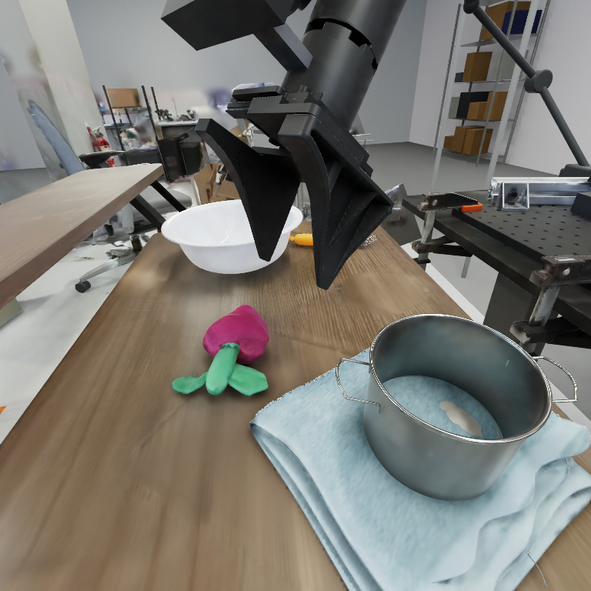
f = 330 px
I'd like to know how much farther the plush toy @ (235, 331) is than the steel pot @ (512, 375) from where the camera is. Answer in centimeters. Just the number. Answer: 10.2
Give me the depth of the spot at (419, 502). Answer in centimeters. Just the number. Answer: 19.1
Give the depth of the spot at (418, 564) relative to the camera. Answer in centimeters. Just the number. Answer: 17.0
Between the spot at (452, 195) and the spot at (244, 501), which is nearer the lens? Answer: spot at (244, 501)
